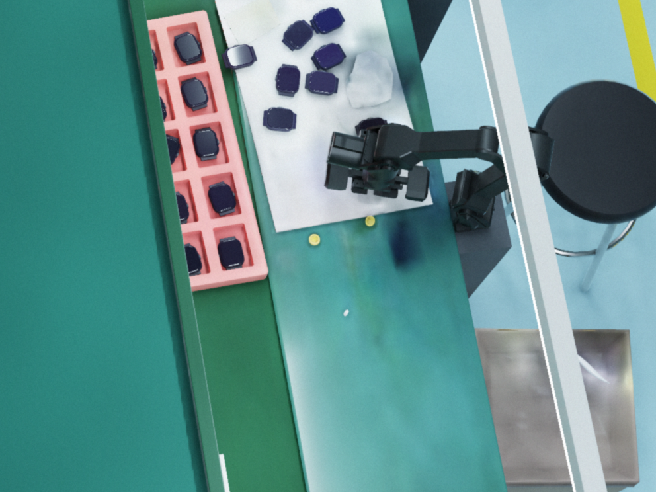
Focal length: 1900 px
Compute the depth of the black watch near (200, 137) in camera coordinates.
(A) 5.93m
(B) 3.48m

B

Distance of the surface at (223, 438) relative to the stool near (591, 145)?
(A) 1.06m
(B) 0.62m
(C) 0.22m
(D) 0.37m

A

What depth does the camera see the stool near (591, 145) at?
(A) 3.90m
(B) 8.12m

A

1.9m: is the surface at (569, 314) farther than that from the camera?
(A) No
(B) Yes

B

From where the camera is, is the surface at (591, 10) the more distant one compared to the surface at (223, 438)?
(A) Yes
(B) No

A

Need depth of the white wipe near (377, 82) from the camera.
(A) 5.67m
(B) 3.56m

B

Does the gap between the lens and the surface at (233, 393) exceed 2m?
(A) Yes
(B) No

A

